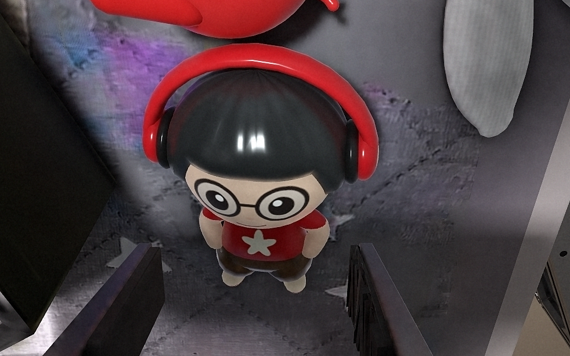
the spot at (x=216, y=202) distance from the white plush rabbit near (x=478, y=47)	89 millimeters.
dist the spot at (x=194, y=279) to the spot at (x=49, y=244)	80 millimeters.
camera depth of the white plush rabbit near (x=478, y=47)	135 millimeters.
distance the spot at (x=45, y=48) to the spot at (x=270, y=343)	158 millimeters.
